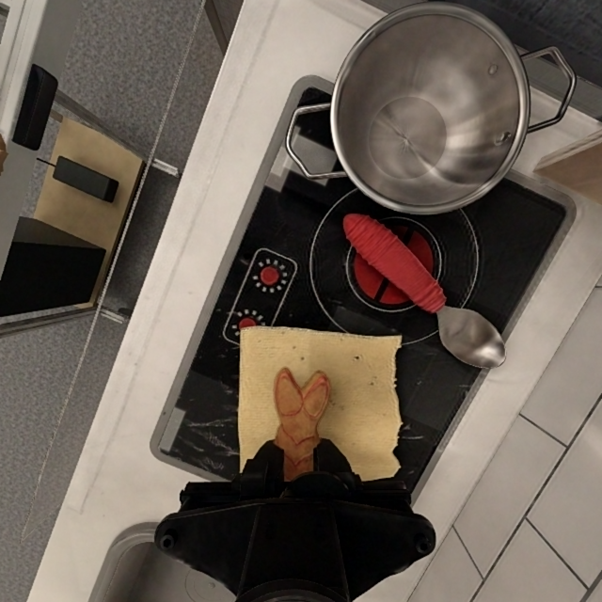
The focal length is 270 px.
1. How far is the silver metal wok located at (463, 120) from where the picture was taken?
6.2 inches.
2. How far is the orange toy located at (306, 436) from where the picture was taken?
5.8 inches.
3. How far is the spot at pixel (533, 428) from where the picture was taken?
7.0 inches.
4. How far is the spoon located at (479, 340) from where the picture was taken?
7.0 inches.
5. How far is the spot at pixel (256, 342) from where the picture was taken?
7.0 inches.
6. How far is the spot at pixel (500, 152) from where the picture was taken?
5.7 inches.
